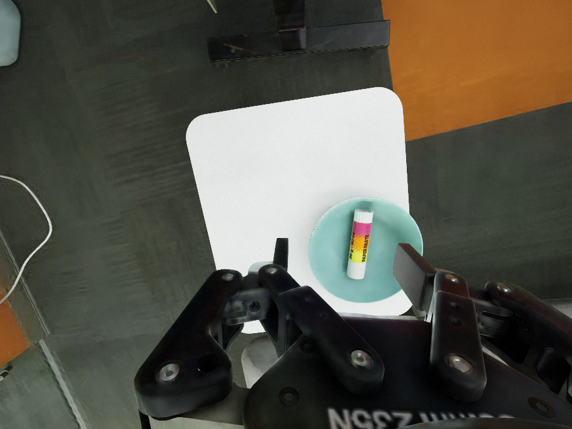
Compute the depth of the spot at pixel [321, 392] in camera coordinates. Answer: approximately 66 mm
Does the camera see the spot at pixel [35, 10] at a greater distance than the multicoloured glue stick seen at [359, 232]? (yes/no) Answer: yes
Can you tell if the spot at pixel [45, 53] is more than 610 mm away from the camera? (yes/no) Answer: yes
Which is farther from the spot the photo was taken from, the spot at pixel [392, 383] or the spot at pixel [385, 176]? Answer: the spot at pixel [385, 176]
Out of the spot at pixel [388, 111] and the spot at pixel [92, 364], which one is the farther away? Answer: the spot at pixel [92, 364]
The spot at pixel [385, 176] to the multicoloured glue stick seen at [359, 232], how far? Answer: approximately 104 mm
Give me the direct distance from the spot at pixel [92, 364] to the spot at pixel [392, 383]. Answer: approximately 1826 mm
Estimate the real-world distance between the spot at pixel [388, 111] and the spot at pixel [321, 392]. Answer: approximately 438 mm
